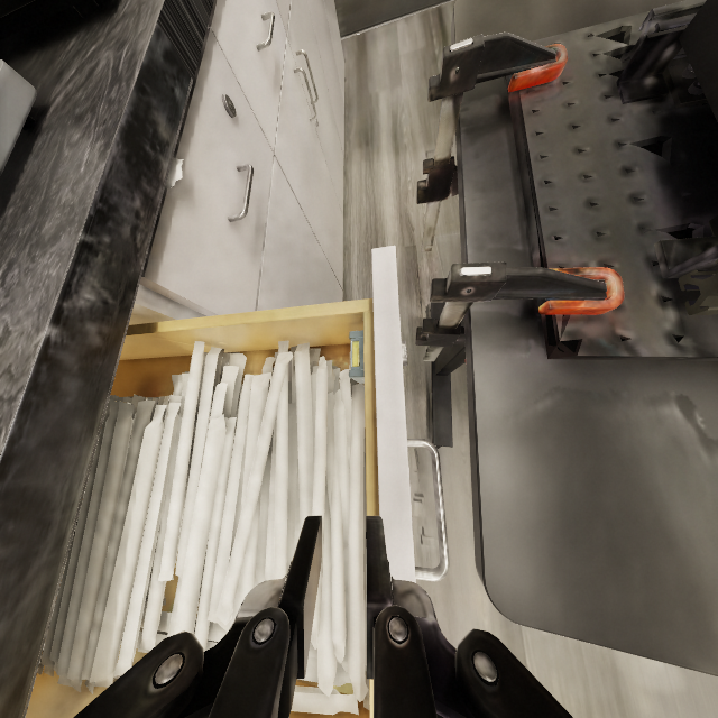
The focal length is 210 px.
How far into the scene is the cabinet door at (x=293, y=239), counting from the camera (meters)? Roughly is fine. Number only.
0.52
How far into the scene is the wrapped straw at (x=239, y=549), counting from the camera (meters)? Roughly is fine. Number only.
0.19
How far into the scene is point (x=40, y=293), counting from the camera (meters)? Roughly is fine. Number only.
0.15
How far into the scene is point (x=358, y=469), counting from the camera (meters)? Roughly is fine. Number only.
0.19
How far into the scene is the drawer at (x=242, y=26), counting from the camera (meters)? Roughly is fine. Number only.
0.37
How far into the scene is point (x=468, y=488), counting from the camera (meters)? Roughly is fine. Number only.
0.80
